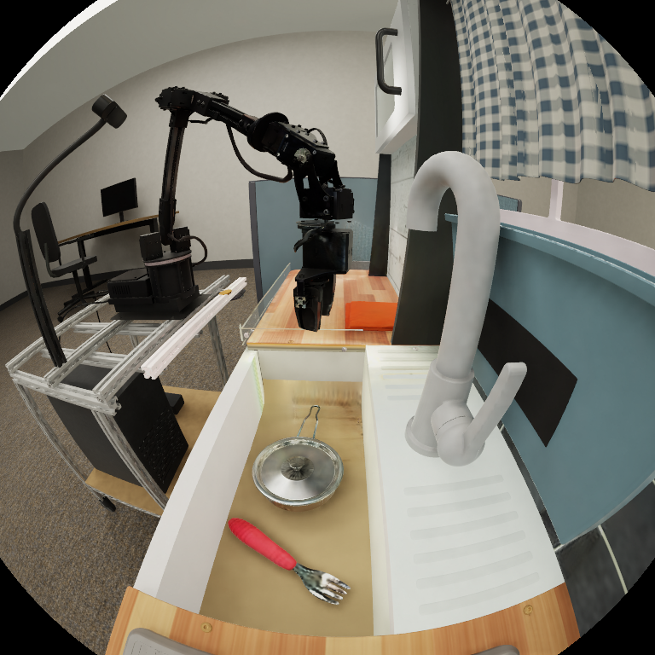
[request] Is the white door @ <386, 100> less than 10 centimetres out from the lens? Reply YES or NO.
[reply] NO.
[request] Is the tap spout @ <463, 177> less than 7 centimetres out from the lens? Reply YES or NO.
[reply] NO.
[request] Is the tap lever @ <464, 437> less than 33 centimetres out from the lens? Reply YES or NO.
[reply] YES.
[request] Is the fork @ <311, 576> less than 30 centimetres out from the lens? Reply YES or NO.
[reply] YES.
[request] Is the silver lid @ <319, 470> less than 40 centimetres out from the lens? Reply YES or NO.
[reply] YES.
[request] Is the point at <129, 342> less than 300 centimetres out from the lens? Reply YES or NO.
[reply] YES.
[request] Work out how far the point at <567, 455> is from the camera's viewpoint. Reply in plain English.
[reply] The z-distance from the camera to the point at <567, 455> is 8.8 centimetres.
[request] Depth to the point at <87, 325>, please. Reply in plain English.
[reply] Along the camera's viewing axis, the point at <87, 325> is 47.3 centimetres out.
